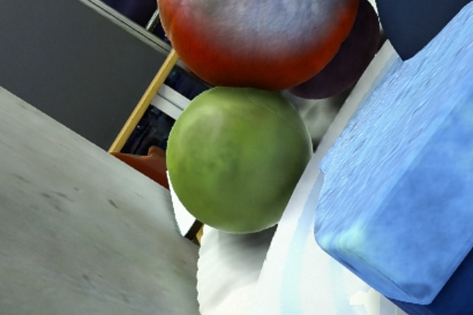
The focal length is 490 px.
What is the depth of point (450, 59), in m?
0.091
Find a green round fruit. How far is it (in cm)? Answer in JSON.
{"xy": [241, 136], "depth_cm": 18.3}
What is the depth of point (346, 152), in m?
0.128
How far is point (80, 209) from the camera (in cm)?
23.3
